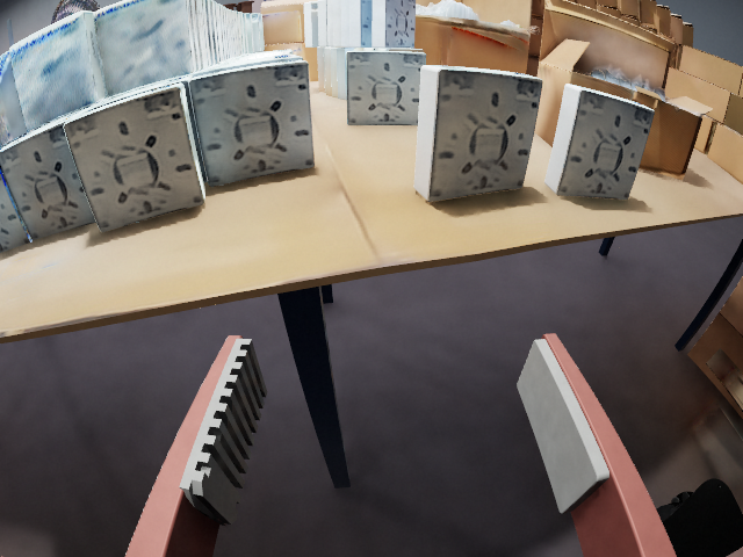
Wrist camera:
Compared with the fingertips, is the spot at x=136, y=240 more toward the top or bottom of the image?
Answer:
top
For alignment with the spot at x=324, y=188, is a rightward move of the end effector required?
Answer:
no
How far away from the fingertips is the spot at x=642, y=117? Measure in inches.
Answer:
about 10.9 inches
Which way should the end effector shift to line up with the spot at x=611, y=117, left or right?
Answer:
right
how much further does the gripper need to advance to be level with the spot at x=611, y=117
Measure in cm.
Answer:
about 16.6 centimeters
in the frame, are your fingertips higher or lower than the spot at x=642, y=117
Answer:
lower
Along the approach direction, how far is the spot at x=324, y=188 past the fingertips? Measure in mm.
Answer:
about 171 millimeters
